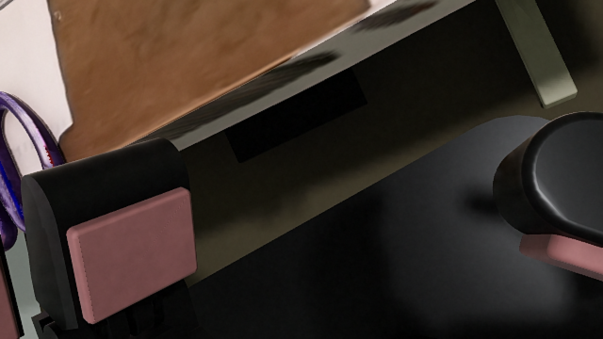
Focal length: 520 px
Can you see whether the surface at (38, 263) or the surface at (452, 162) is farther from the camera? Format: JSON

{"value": "surface at (452, 162)"}

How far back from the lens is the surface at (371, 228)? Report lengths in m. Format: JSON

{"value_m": 0.548}

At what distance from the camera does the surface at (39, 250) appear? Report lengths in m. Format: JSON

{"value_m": 0.095}

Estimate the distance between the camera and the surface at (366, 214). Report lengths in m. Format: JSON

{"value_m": 0.551}

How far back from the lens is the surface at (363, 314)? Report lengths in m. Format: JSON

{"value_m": 0.549}

